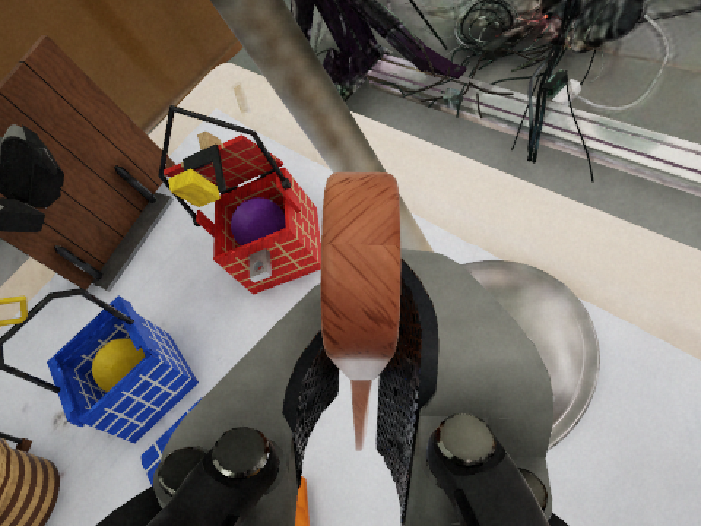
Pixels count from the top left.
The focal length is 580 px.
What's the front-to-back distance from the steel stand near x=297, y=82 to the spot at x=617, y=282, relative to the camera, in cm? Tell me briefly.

I'd say 21.2 cm.

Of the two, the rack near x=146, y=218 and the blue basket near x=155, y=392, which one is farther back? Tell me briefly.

The rack is deeper.

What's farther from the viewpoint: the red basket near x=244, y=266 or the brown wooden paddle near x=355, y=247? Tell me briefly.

The more distant is the red basket.

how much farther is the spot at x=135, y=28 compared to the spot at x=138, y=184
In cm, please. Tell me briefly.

It's 121.3 cm deeper.

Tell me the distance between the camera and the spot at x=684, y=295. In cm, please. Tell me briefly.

Somewhere near 38.3 cm.

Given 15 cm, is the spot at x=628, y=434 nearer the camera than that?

No.

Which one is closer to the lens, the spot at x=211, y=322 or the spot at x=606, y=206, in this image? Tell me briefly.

It's the spot at x=211, y=322.

